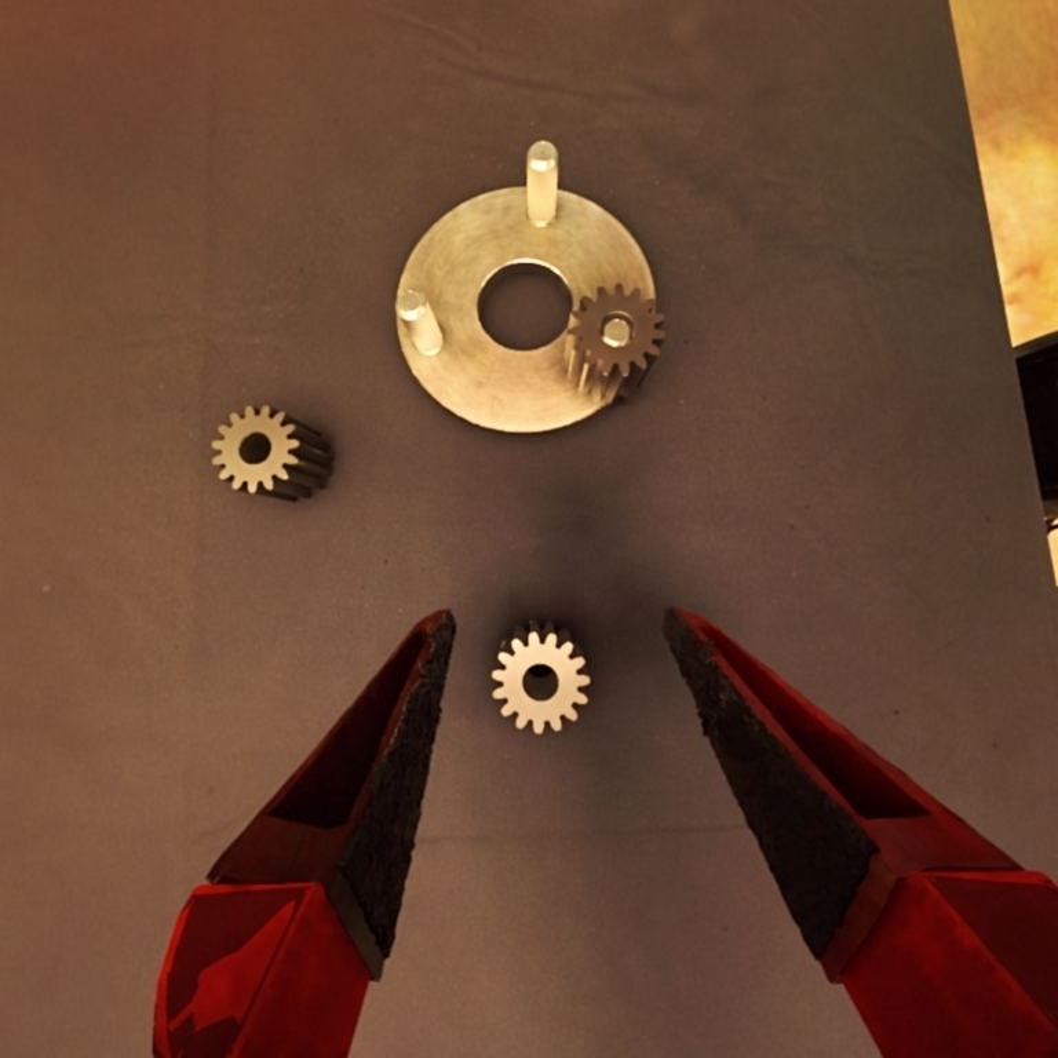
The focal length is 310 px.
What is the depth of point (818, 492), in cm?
16.2
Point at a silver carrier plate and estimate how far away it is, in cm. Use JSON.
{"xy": [571, 229], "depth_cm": 16.8}
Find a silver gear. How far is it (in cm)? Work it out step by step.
Pixel: (506, 670)
Endpoints: (494, 697), (584, 657)
Size in the image = √((584 − 494)² + (697 − 657)²) = 98 px
Actual size ≈ 4.2 cm
Distance from the camera = focal length × actual size / size in the image = 310 × 4.2 / 98 = 13.3 cm
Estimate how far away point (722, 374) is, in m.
0.168
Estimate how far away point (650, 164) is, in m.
0.179
